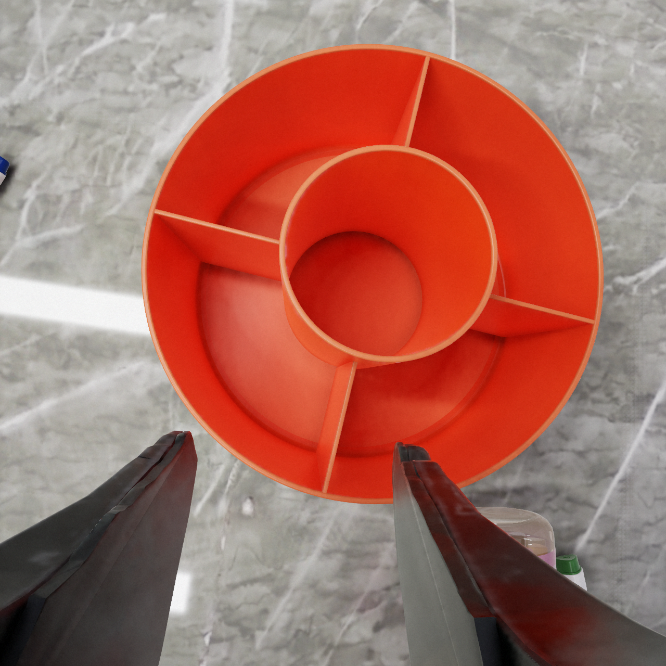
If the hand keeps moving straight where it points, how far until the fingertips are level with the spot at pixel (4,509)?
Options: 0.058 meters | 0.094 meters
0.058 meters
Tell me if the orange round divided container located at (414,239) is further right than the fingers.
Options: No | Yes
Yes
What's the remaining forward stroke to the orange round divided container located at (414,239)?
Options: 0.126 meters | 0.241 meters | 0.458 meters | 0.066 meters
0.126 meters
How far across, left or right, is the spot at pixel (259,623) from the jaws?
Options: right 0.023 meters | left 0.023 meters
left 0.023 meters
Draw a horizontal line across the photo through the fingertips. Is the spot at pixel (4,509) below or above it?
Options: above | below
below
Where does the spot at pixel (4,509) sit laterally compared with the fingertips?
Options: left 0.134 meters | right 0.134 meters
left 0.134 meters
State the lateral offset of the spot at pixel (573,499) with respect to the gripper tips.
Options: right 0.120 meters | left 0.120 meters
right 0.120 meters
